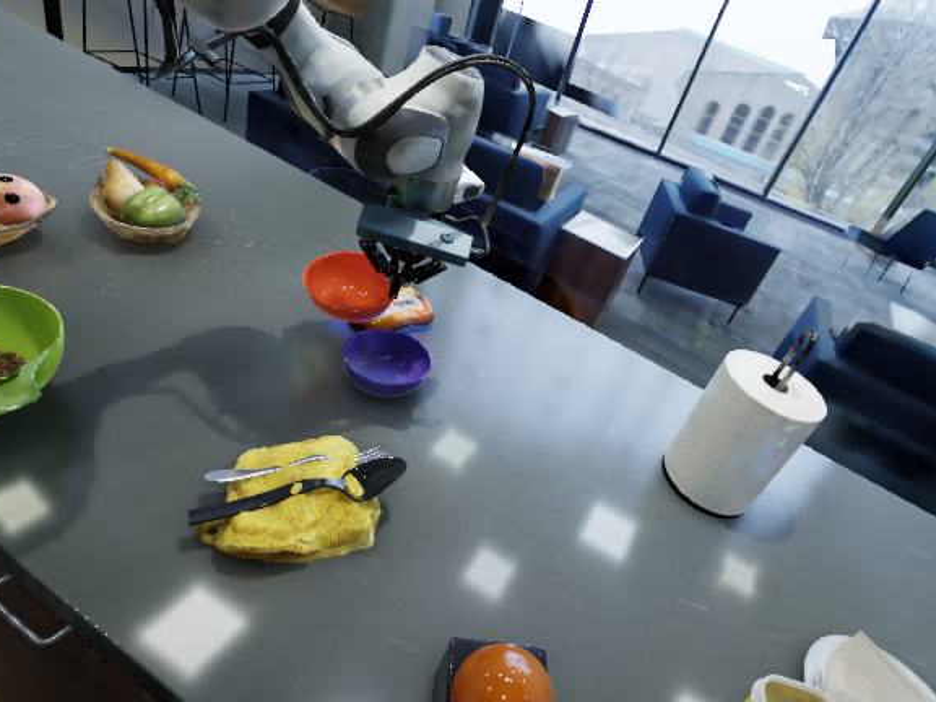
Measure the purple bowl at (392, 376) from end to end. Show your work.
True size ≈ 14.1 cm
Edge pixels: (343, 363), (431, 363)
Size in pixels = 431 - 343 = 88 px
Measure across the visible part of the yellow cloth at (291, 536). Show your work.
True size ≈ 7.1 cm
Edge pixels: (283, 500), (298, 562)
Size in pixels = sqrt((298 - 283)^2 + (562 - 500)^2) = 64 px
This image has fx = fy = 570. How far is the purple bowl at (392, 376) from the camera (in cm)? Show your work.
Distance = focal length * true size / size in pixels = 570 * 14.1 / 88 = 91.3 cm
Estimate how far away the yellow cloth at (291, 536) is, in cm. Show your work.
Distance = focal length * true size / size in pixels = 570 * 7.1 / 64 = 63.2 cm
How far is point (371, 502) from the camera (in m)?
0.661
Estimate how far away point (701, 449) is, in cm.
85.6
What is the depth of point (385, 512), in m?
0.706
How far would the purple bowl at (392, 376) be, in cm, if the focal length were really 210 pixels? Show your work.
Distance = focal length * true size / size in pixels = 210 * 14.1 / 88 = 33.6 cm
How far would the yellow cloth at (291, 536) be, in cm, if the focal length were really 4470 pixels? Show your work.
Distance = focal length * true size / size in pixels = 4470 * 7.1 / 64 = 495.9 cm
